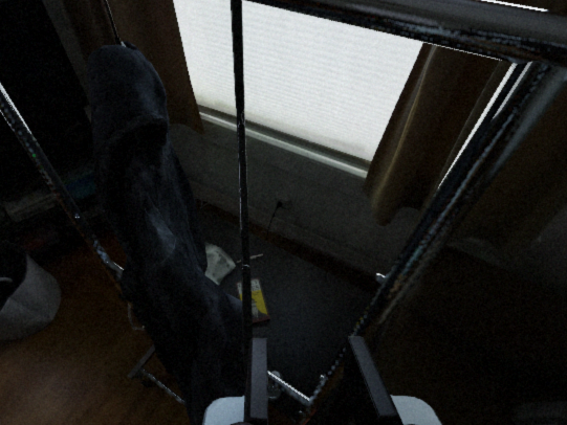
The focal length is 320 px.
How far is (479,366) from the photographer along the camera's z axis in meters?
1.223

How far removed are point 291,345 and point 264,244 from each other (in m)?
0.470

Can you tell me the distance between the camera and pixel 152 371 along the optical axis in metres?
1.517

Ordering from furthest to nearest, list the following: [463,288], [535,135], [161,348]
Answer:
[463,288]
[535,135]
[161,348]

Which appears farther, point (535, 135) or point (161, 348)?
point (535, 135)

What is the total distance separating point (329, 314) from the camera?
1.299 m

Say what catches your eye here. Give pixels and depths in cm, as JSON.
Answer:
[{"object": "dark grey garment", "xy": [159, 225], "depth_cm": 25.1}, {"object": "clothes rack", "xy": [451, 16], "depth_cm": 14.7}]

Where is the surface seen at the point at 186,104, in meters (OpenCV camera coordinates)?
(-0.467, -0.515, 1.485)

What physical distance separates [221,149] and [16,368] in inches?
58.93

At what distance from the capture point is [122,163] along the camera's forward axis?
342 millimetres

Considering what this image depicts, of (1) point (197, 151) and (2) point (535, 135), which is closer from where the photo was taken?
(2) point (535, 135)

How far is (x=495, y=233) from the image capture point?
46.23 inches

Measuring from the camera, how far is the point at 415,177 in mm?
1192

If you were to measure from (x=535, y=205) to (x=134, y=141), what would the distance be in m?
1.163

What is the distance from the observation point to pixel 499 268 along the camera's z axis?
3.849ft

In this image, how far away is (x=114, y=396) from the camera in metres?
1.436

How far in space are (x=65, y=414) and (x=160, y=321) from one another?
5.210 feet

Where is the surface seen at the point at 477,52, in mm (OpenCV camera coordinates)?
(90, -74, 154)
